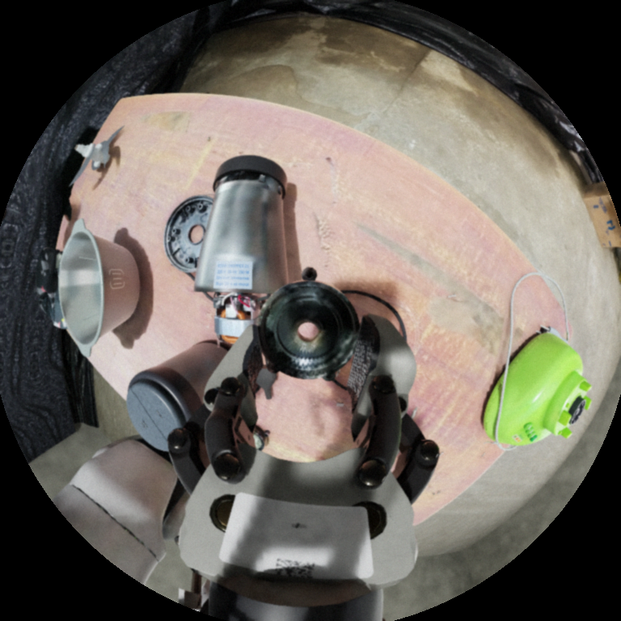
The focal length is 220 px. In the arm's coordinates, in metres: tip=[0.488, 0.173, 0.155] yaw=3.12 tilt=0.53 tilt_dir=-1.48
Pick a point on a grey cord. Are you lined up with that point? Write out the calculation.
Grey cord: pixel (521, 279)
Going straight down, the gripper lands at: (318, 301)
Offset right in the picture ≈ 0.313 m
Offset up in the picture ≈ 0.047 m
Picture right, in the arm's axes = (cos(yaw), sin(yaw)) = (cos(3.12), sin(3.12)) = (-1.000, 0.022)
Picture up, in the arm's axes = (-sin(yaw), cos(yaw)) = (-0.022, -1.000)
Move = offset right × picture right + offset up × picture up = 0.313 × (-1.000, 0.022) + 0.047 × (-0.022, -1.000) = (-0.314, -0.040) m
Goal = tip + move = (0.488, 0.173) + (-0.314, -0.040) = (0.174, 0.133) m
Distance to move = √((-0.314)² + (-0.040)²) = 0.317 m
Lined up (within 0.02 m)? 0.317 ≥ 0.02, so no
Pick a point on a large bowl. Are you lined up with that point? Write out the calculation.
Large bowl: pixel (108, 276)
Going straight down, the gripper lands at: (318, 301)
Offset right in the picture ≈ -0.268 m
Offset up in the picture ≈ 0.038 m
Picture right, in the arm's axes = (cos(yaw), sin(yaw)) = (cos(3.12), sin(3.12)) = (-1.000, 0.022)
Picture up, in the arm's axes = (-sin(yaw), cos(yaw)) = (-0.022, -1.000)
Move = offset right × picture right + offset up × picture up = -0.268 × (-1.000, 0.022) + 0.038 × (-0.022, -1.000) = (0.267, -0.044) m
Goal = tip + move = (0.488, 0.173) + (0.267, -0.044) = (0.755, 0.129) m
Distance to move = √(0.267² + (-0.044)²) = 0.271 m
Lined up (within 0.02 m)? 0.271 ≥ 0.02, so no
